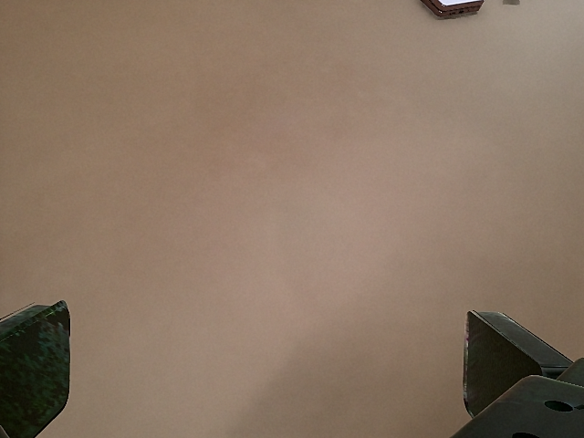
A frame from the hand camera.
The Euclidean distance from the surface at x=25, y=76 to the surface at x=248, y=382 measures 11.4 in.
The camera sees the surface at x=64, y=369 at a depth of 4.6 in.
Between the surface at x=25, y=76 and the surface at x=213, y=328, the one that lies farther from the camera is the surface at x=25, y=76.
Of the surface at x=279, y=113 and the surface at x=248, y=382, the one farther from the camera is the surface at x=279, y=113.
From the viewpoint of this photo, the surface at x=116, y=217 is 14.5 in away.
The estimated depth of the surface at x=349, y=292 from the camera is 14.9 in.
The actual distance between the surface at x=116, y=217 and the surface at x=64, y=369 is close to 10.3 in.
